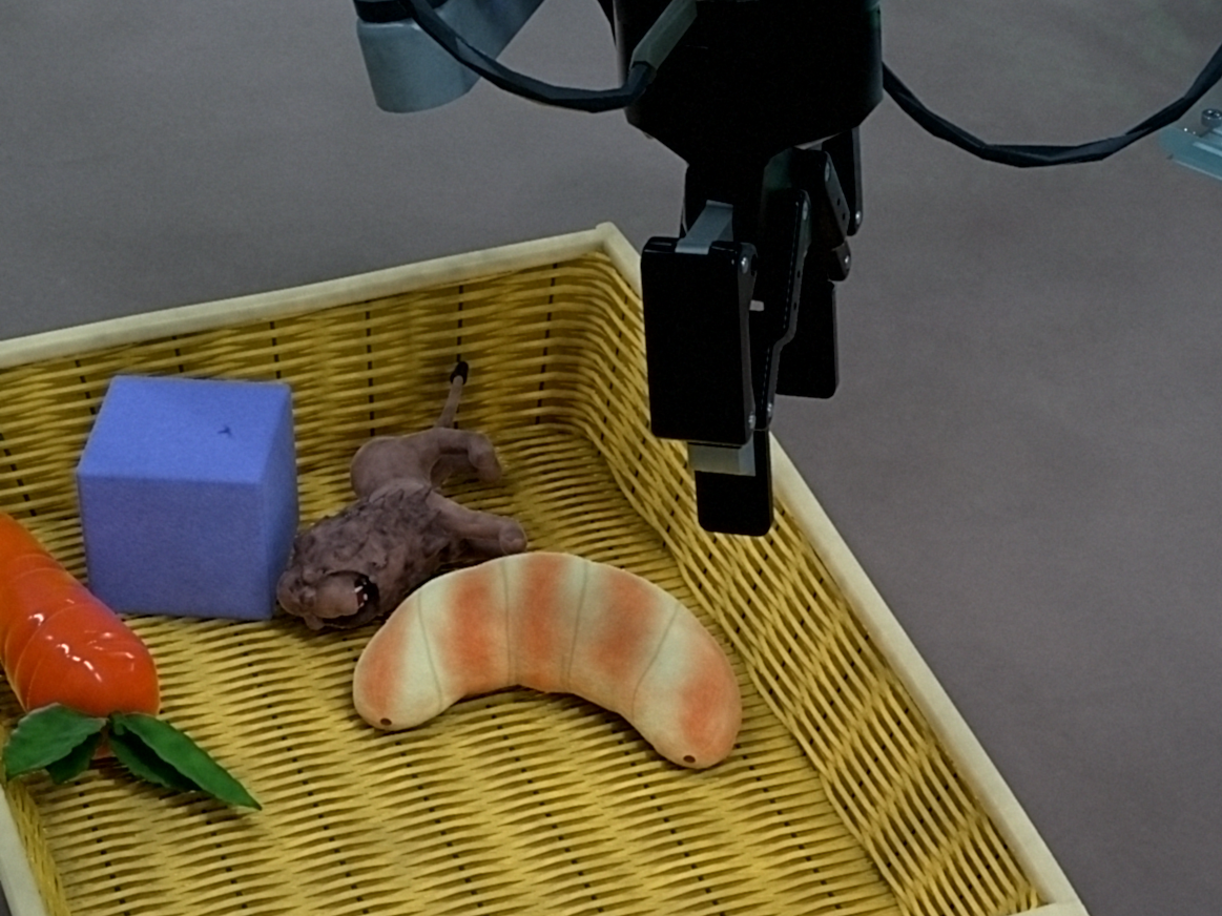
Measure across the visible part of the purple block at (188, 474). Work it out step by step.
Physical span ≈ 8.2 cm
Opposite edges: (181, 616), (194, 379)
Apparent span = √((194 − 181)² + (616 − 379)²) = 237 px
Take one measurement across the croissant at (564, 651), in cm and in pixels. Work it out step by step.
Physical span ≈ 11.7 cm
Opposite edges: (379, 629), (734, 673)
Apparent span = √((734 − 379)² + (673 − 629)²) = 358 px
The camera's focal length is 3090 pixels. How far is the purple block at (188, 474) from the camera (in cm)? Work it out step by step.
Distance = focal length × physical span / apparent span = 3090 × 8.2 / 237 = 106.9 cm
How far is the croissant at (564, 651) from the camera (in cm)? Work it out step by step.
Distance = focal length × physical span / apparent span = 3090 × 11.7 / 358 = 101.0 cm
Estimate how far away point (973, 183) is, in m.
1.32
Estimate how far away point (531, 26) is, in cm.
143.6
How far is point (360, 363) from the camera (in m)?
1.13
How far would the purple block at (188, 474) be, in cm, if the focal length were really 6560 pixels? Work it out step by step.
Distance = focal length × physical span / apparent span = 6560 × 8.2 / 237 = 227.0 cm
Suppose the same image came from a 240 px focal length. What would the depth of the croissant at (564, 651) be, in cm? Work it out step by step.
Distance = focal length × physical span / apparent span = 240 × 11.7 / 358 = 7.8 cm
